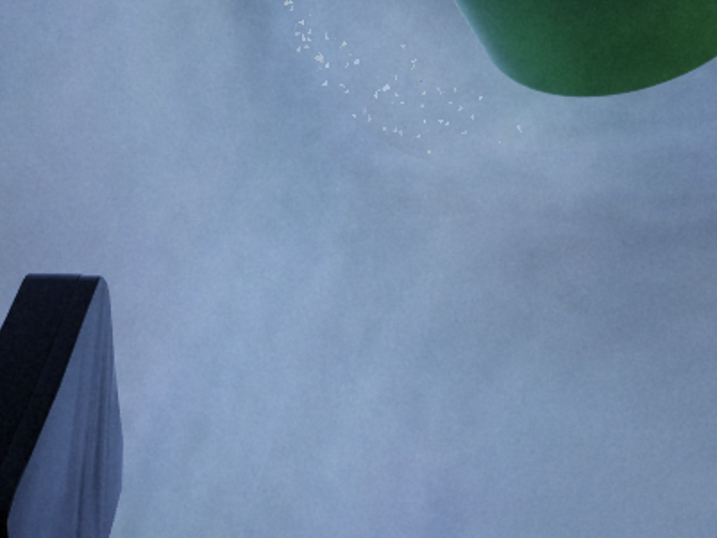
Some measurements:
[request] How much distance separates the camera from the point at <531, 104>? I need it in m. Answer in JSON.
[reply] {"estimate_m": 0.337}
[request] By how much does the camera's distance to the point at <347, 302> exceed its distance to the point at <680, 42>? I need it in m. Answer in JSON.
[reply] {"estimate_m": 0.047}
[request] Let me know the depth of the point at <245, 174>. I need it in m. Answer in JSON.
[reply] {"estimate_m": 0.303}
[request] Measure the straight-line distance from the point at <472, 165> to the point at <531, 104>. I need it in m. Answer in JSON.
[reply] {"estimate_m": 0.018}
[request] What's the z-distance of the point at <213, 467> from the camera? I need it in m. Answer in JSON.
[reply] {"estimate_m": 0.271}
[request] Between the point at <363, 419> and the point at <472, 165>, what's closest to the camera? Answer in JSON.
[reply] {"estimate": "point at <363, 419>"}
